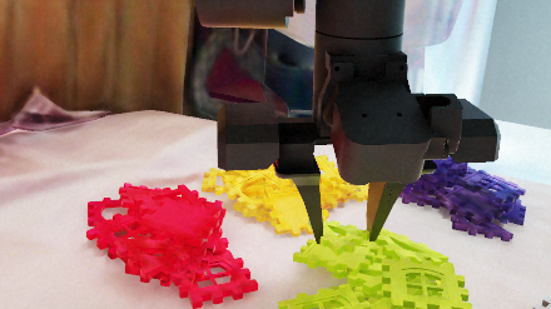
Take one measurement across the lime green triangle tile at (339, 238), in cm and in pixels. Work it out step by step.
Physical span ≈ 2.8 cm
Opposite edges: (323, 235), (361, 244)
Span in the image = √((361 - 323)² + (244 - 235)²) = 39 px
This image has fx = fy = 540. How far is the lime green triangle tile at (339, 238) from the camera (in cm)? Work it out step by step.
Depth = focal length × physical span / span in the image = 540 × 2.8 / 39 = 38.8 cm
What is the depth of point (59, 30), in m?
0.688
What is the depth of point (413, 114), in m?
0.308
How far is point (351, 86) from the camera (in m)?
0.326
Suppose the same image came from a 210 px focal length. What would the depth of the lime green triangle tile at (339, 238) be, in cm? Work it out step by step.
Depth = focal length × physical span / span in the image = 210 × 2.8 / 39 = 15.1 cm
